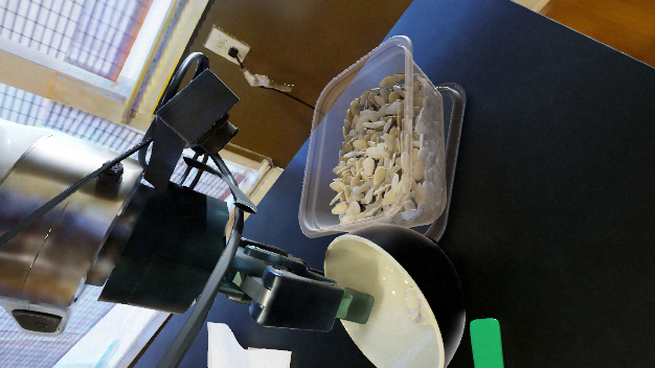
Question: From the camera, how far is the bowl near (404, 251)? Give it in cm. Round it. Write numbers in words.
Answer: twenty-one centimetres

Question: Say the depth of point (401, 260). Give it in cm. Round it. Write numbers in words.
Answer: twenty centimetres

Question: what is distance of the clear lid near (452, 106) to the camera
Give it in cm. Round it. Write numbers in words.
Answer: thirty-one centimetres

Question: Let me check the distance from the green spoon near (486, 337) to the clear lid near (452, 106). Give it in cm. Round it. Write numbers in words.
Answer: twenty centimetres

